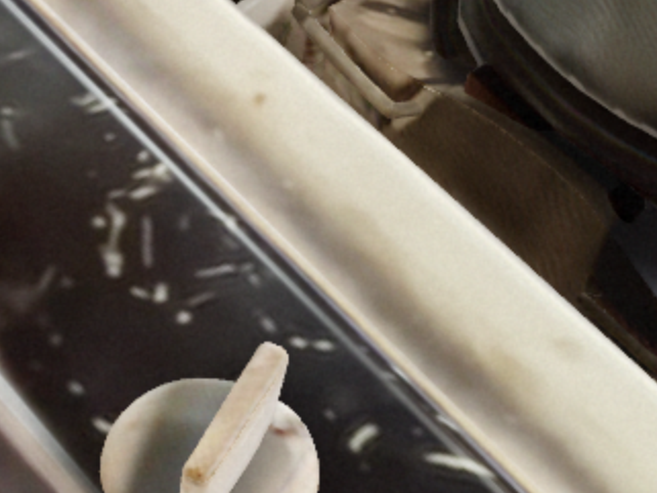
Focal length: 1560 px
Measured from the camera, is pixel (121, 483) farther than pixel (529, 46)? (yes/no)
no
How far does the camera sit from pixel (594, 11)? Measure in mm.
410mm
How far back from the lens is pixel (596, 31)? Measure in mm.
414mm
